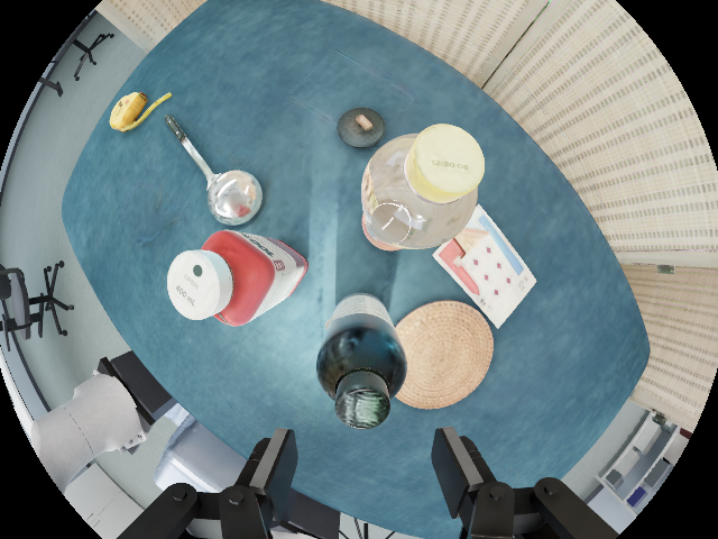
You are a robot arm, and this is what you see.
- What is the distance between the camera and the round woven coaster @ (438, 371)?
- 307 millimeters
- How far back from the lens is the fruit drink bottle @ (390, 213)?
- 122 millimeters
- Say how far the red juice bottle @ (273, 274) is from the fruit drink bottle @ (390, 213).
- 95 millimeters
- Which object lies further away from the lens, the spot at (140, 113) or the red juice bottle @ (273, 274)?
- the spot at (140, 113)
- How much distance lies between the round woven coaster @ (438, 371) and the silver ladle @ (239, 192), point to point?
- 331 millimeters
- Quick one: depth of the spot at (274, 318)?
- 311 millimeters
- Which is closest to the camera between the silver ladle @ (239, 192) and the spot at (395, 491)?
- the silver ladle @ (239, 192)
